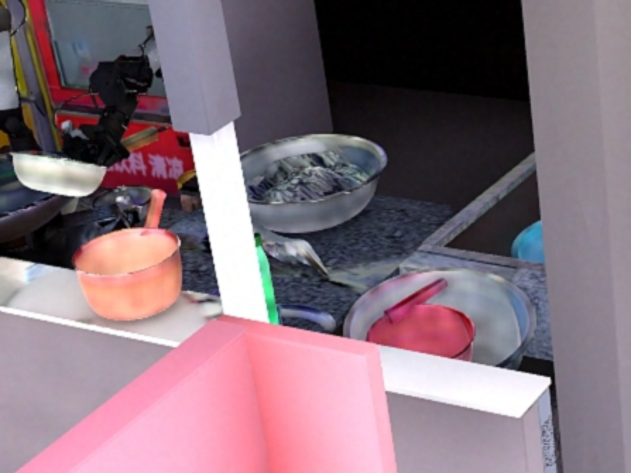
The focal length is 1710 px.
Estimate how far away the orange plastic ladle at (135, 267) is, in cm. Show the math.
Real size ~ 20.5 cm
Edges: (89, 304), (177, 235)
Size in pixels = sqrt((177 - 89)**2 + (304 - 235)**2) = 112 px
Depth = focal length * real size / size in pixels = 1710 * 20.5 / 112 = 313.0 cm
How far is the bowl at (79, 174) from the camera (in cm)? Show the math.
Real size ~ 16.2 cm
Edges: (14, 168), (99, 182)
Size in pixels = sqrt((99 - 14)**2 + (182 - 168)**2) = 86 px
Depth = focal length * real size / size in pixels = 1710 * 16.2 / 86 = 322.1 cm
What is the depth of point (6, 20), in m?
4.095
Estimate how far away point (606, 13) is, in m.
2.460
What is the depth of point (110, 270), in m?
3.224
